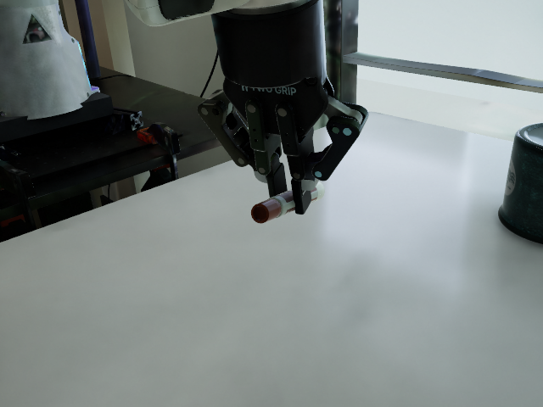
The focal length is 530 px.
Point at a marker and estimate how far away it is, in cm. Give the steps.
Position in the image: (285, 203)
Endpoints: (279, 194), (288, 212)
Size in the image = √((288 − 279)² + (212 − 194)²) = 20 px
Physical size ≈ 1.6 cm
Distance = focal length × physical size ÷ size in the image = 530 × 1.6 ÷ 20 = 42.4 cm
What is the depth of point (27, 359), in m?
0.406
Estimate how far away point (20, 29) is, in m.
0.689
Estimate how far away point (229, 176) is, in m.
0.703
